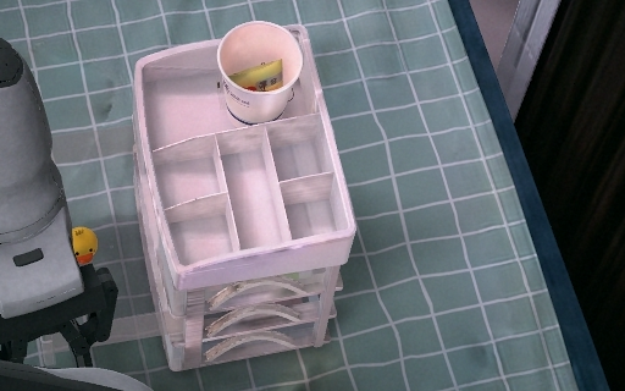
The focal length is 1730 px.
1. Could you estimate how far the white paper cup located at (x=255, y=38) is from the camera? I need it in m.
1.53 metres.
2. How much distance lies between the surface at (x=206, y=61) and the white paper cup located at (x=255, y=38), point to point? I need it in m.
0.06 metres.
3. the depth at the surface at (x=231, y=266)? I need it in m.
1.47 metres.
4. Any idea how far the surface at (x=231, y=266) is from the surface at (x=386, y=128)? I need it in m.
0.38 metres.
